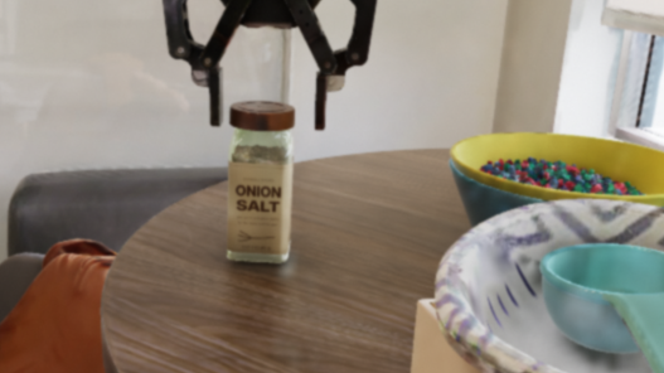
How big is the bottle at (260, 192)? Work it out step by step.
Physical size ≈ 9.2 cm
Edge pixels: (259, 261), (261, 131)
Size in pixels = sqrt((261 - 259)^2 + (261 - 131)^2) = 130 px
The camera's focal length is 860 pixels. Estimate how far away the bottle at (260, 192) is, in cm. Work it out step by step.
Depth = focal length * physical size / size in pixels = 860 * 9.2 / 130 = 60.9 cm
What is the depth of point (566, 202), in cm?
39.4
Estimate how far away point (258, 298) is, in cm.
54.8
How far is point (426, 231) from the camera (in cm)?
68.5
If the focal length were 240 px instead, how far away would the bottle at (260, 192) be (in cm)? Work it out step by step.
Depth = focal length * physical size / size in pixels = 240 * 9.2 / 130 = 17.0 cm
